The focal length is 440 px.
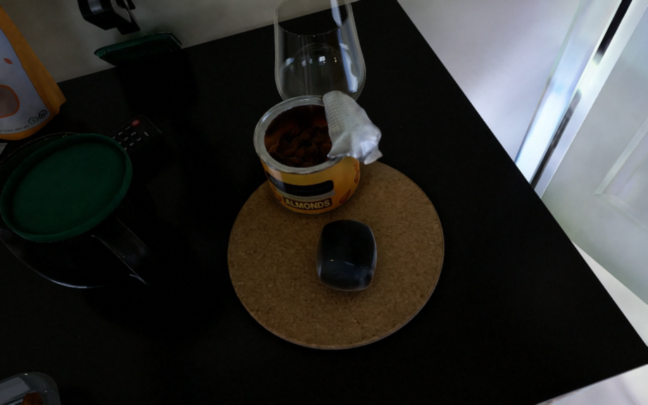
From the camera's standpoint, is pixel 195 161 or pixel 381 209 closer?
pixel 381 209

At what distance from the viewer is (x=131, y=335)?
0.359 m

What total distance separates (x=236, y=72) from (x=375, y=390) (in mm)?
383

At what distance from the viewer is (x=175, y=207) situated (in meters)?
0.425

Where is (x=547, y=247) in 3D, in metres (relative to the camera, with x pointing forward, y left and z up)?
(0.365, -0.183, -0.037)

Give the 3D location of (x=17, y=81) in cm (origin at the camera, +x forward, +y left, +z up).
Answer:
(46.3, 32.0, 12.6)

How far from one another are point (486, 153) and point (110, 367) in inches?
14.77

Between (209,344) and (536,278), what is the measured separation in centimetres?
26.3

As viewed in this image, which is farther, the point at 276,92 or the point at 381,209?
the point at 276,92

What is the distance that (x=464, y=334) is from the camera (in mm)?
333

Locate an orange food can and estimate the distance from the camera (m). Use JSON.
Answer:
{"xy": [304, 186], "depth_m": 0.357}

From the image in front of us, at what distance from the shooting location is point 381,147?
0.440 metres

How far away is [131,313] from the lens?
1.210 feet

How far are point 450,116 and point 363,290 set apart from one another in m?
0.213

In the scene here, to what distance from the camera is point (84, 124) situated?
19.78 inches

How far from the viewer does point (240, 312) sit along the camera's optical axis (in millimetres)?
360

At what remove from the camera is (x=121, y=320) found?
1.202 feet

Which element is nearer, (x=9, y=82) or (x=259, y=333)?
(x=259, y=333)

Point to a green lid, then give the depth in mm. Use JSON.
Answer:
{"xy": [59, 211], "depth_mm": 295}
